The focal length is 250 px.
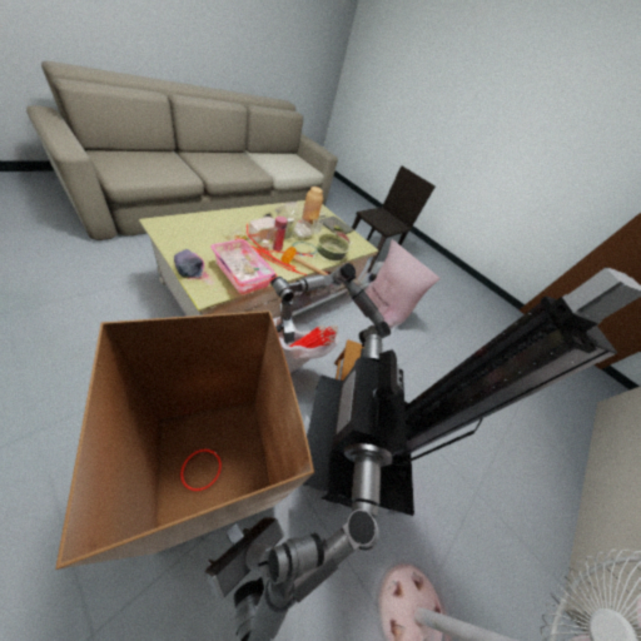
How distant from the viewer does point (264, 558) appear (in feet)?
1.616

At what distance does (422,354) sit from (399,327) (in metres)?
0.299

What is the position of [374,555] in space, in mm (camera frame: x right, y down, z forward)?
(252, 1086, 1175)

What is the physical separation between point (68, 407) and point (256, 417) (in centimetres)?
88.9

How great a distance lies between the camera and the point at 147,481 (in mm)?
964

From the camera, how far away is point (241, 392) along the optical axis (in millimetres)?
1322

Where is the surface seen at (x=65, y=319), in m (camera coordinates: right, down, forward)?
(-1.501, -0.004, 1.496)

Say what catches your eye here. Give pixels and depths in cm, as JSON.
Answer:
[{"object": "dark grey pouch", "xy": [185, 267], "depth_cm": 128.2}, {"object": "large brown box", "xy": [138, 463], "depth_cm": 88.3}, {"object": "pink cushion", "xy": [392, 303], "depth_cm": 207.2}, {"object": "orange-brown bottle", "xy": [311, 198], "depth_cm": 177.7}, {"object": "pink plastic basket", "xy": [242, 286], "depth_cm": 126.4}]

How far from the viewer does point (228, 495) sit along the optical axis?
1.161m

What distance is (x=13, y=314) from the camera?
56.55 inches

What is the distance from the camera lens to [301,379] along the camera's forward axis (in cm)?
164.9

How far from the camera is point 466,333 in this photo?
7.923 feet

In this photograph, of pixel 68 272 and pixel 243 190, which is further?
pixel 243 190

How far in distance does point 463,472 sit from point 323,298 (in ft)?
4.790

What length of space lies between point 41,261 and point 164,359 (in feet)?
5.287

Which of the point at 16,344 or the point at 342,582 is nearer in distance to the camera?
the point at 342,582

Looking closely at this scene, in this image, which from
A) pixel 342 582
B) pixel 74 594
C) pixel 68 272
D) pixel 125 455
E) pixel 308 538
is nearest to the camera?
pixel 308 538

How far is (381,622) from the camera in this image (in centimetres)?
103.5
